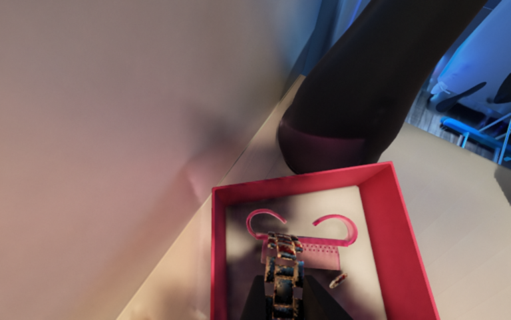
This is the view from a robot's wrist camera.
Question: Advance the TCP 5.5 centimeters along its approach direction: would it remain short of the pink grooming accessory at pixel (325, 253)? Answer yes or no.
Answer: no

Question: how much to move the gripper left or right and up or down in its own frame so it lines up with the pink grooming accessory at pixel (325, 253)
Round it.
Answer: 3 centimeters right, 2 centimeters down

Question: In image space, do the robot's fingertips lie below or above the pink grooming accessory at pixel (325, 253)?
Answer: below

